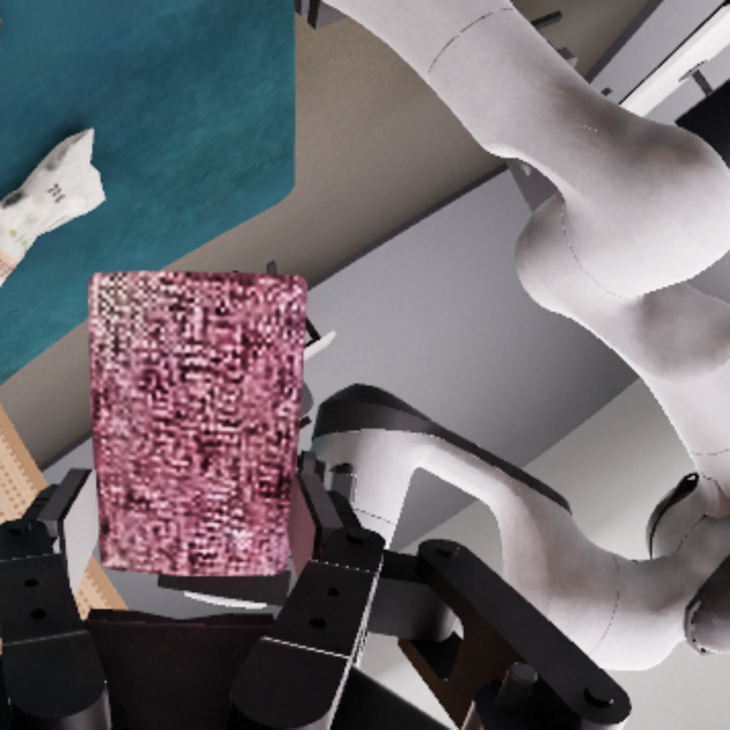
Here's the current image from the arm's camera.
depth at the playing card @ (232, 398) (centimetres)	14
depth to the spot at (534, 562) (centimetres)	45
the spot at (177, 700) observed depth (centimetres)	6
farther from viewpoint the spot at (368, 415) vs the spot at (530, 622)	spot at (368, 415)
the spot at (515, 68) observed depth (centimetres)	38
